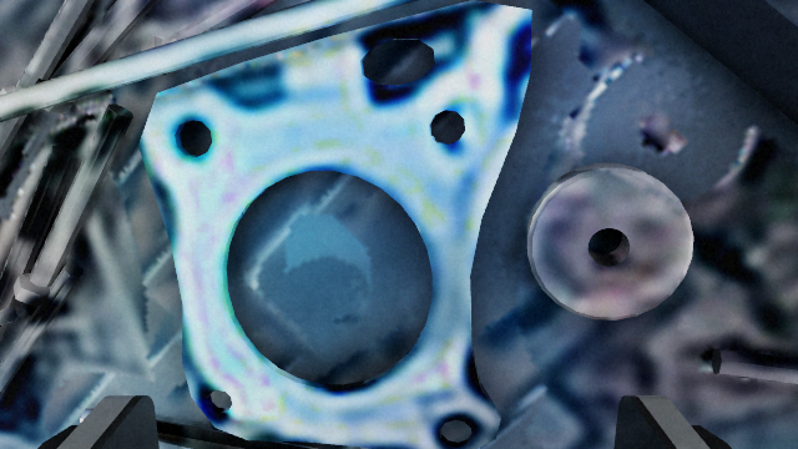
What's the image-vertical offset of the metal gasket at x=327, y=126 from the gripper's line in the wrist camera (cm)?
5.5 cm up
How far must the jaws travel forward to reach the level of the metal gasket (cm)?
Approx. 2.1 cm
pointing line of jaws within 5 cm of the thin dark rod
Reply YES or NO.
NO
From the wrist camera view, is the spot at x=625, y=334 on the gripper's left side? Reply YES or NO.
NO
To center the gripper on the washer, go left or right?
Right
What's the fingertip-to-target distance if the target is the spot at x=241, y=331 (cm)?
Approx. 4.4 cm
